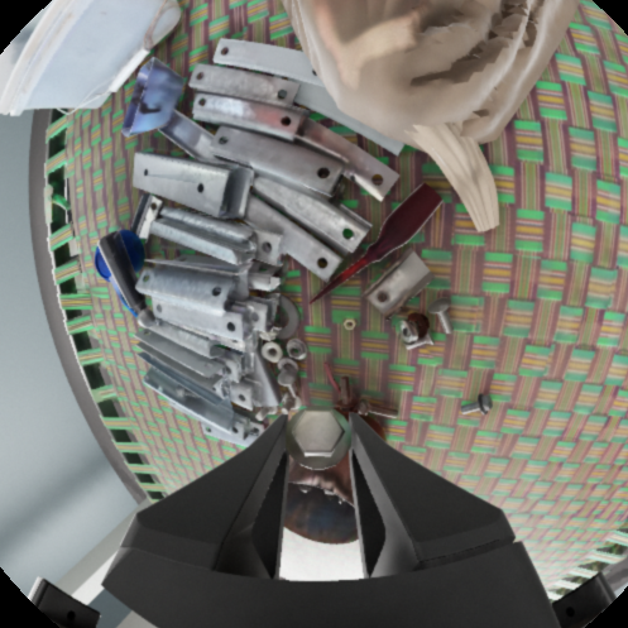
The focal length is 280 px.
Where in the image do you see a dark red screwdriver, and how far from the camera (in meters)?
(392, 233), 0.234 meters

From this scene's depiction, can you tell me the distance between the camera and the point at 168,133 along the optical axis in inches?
10.58

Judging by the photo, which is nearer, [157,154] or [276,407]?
[157,154]

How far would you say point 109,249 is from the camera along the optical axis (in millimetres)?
284

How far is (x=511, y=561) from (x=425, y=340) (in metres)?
0.258

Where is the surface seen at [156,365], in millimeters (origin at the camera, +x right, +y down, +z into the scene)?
(-234, 77, 371)

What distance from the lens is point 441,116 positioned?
0.113 m

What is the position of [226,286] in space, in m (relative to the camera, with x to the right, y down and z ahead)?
(-0.089, -0.028, 0.280)

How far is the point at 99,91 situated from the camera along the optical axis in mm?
240

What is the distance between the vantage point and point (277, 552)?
0.224 ft

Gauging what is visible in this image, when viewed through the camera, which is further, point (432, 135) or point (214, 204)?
point (214, 204)

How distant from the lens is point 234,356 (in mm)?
337

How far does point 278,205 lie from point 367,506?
0.866 ft

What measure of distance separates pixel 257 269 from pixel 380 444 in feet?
0.797

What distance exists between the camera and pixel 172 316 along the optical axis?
0.313 m

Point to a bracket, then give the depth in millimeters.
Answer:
(243, 85), 222 millimeters

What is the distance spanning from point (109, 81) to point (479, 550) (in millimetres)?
539

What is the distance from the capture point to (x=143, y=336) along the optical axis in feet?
1.129

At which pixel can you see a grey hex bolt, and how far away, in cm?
(329, 440), 8.9 cm

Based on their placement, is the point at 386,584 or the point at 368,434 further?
the point at 368,434
